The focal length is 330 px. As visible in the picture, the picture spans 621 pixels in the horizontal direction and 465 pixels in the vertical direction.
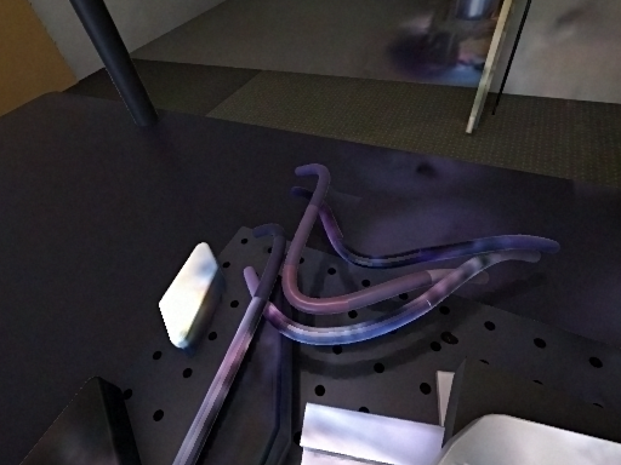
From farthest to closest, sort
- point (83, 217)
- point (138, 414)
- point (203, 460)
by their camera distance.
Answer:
point (83, 217) → point (138, 414) → point (203, 460)

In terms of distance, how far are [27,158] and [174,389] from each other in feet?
1.318

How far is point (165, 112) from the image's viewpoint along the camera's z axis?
448mm

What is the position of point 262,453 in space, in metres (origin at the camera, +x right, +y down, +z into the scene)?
(-0.019, 0.089, 0.131)

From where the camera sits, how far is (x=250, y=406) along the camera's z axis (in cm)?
14.3

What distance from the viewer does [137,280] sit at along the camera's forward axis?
0.842 ft

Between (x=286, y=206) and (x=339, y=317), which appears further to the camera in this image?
(x=286, y=206)

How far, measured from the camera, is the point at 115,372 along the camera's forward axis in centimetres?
20.8

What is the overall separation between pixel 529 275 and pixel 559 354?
0.196 feet

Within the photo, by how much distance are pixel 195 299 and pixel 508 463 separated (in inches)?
6.67

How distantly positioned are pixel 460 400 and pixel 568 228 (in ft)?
0.672

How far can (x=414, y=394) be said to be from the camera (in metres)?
0.178

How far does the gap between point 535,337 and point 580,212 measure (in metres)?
0.131

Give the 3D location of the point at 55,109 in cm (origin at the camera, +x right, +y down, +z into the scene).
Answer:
(-40.1, -19.4, 49.2)

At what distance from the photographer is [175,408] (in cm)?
18.2

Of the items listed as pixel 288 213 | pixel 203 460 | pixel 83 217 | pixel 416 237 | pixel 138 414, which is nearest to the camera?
pixel 203 460

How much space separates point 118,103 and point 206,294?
427 mm

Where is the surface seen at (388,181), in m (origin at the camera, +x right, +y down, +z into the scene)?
(0.073, -0.048, 0.309)

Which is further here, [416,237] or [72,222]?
[72,222]

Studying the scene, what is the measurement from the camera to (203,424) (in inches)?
5.12

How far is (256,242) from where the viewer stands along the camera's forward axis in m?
0.259

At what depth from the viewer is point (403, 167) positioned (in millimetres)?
320

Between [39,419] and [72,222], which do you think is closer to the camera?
[39,419]
